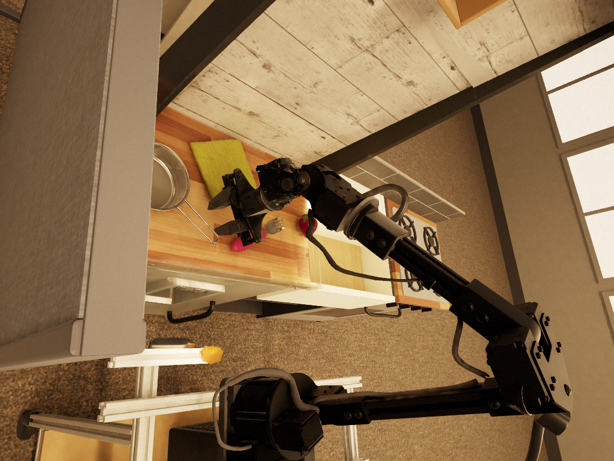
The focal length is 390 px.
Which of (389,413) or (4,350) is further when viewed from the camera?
(389,413)

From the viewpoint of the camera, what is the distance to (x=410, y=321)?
2.076 metres

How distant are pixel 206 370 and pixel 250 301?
0.247 metres

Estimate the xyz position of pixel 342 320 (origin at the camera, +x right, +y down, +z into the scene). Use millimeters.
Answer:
(148, 381, 1633)

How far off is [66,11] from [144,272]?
370mm

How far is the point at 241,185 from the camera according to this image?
1.619 feet

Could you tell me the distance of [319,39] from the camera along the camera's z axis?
0.478 meters

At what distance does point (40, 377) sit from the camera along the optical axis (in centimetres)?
81.4

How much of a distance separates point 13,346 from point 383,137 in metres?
0.578

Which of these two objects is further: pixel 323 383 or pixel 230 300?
pixel 230 300

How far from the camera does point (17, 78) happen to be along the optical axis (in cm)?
73.6

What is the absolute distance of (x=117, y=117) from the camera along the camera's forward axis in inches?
9.76

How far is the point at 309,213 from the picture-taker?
1.327 feet

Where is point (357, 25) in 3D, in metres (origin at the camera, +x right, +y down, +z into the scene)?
(0.060, -0.244, 0.460)

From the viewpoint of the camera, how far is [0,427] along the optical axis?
0.748 metres

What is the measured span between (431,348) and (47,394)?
6.151 ft
